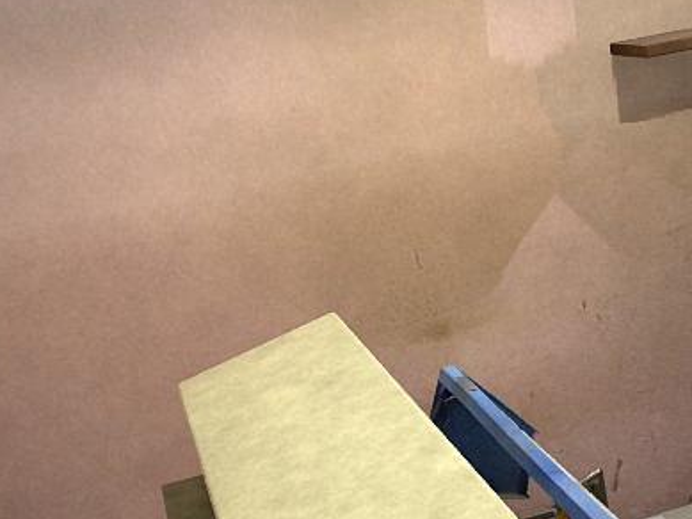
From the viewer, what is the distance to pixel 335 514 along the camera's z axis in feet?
3.264

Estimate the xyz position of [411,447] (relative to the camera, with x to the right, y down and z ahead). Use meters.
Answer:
(0.065, 0.186, 1.058)

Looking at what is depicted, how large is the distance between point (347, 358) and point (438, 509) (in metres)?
0.407

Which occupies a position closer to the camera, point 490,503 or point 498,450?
point 490,503

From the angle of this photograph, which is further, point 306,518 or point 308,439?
point 308,439

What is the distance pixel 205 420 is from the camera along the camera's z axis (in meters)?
1.313

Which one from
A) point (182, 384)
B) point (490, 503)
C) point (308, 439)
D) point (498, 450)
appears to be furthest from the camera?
point (498, 450)

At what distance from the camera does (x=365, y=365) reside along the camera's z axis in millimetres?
1284

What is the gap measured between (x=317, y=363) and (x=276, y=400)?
0.085 metres

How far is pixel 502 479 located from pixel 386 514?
25.93 inches

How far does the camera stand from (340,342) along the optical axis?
1.381m

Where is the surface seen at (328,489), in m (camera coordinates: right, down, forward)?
(-0.017, 0.225, 1.043)

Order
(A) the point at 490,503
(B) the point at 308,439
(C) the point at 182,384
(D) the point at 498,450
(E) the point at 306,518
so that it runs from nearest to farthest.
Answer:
1. (A) the point at 490,503
2. (E) the point at 306,518
3. (B) the point at 308,439
4. (C) the point at 182,384
5. (D) the point at 498,450

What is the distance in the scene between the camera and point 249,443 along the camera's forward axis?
1205 millimetres

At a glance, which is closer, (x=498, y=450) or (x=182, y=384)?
(x=182, y=384)

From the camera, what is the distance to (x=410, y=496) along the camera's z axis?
3.195ft

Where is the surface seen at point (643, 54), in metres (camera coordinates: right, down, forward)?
(0.468, -0.323, 1.692)

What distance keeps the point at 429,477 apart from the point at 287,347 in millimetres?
477

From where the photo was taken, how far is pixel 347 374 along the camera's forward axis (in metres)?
1.280

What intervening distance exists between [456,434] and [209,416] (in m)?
0.404

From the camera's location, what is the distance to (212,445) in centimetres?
123.8

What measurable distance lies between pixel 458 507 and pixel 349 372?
0.375 meters

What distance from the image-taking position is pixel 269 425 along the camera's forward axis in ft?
4.032
